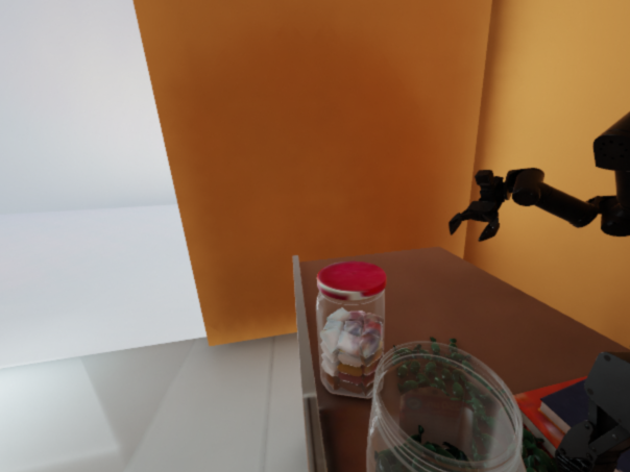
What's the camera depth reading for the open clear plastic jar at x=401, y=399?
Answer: About 27.1 centimetres.
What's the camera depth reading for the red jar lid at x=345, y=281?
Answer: About 36.8 centimetres.
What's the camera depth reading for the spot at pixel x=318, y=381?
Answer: About 44.1 centimetres.
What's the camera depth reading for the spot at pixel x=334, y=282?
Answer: About 36.8 centimetres.
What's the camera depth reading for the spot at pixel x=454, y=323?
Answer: About 53.5 centimetres.
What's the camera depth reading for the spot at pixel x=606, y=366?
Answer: About 16.8 centimetres.
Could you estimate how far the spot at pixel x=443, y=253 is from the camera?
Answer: About 93.0 centimetres.
